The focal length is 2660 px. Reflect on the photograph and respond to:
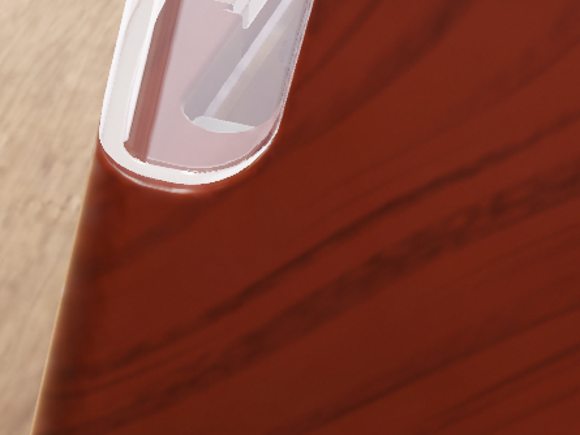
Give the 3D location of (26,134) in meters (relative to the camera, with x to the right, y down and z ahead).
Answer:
(-0.033, -0.010, 0.333)

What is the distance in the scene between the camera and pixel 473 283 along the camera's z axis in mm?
197

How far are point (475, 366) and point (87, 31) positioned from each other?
165 mm

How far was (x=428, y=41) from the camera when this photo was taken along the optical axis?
19.1 cm

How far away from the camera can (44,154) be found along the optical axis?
32.9 centimetres

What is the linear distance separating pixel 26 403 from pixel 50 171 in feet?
0.16

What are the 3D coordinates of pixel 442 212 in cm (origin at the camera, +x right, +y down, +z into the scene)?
(1.1, 0.0, 19.6)

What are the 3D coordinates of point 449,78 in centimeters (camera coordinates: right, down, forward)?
(1.1, -1.0, 19.1)

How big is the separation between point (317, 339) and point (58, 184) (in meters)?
0.12

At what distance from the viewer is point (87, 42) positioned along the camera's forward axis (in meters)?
0.35

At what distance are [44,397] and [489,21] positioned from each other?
0.172 ft

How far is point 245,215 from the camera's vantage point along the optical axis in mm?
201

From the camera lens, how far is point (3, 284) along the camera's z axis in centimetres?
30.5

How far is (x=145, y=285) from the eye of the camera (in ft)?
0.68

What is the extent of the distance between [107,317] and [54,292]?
0.10 metres

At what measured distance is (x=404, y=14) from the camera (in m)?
0.19

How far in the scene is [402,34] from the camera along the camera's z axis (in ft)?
0.63
